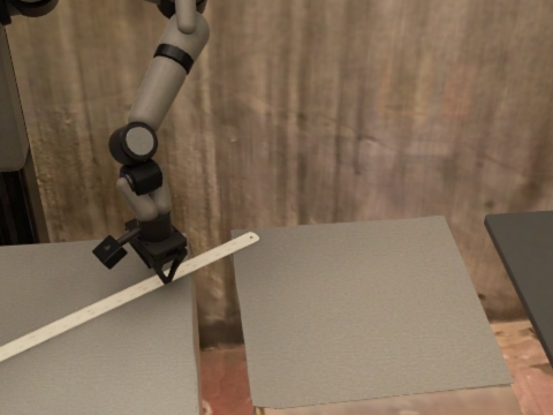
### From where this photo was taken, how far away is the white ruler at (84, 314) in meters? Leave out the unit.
1.49

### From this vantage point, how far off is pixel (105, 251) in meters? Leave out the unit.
1.44

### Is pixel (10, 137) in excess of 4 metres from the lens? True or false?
false

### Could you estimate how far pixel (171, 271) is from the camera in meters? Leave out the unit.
1.53

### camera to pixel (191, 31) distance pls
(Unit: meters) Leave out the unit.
1.45

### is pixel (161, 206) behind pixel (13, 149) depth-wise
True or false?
false

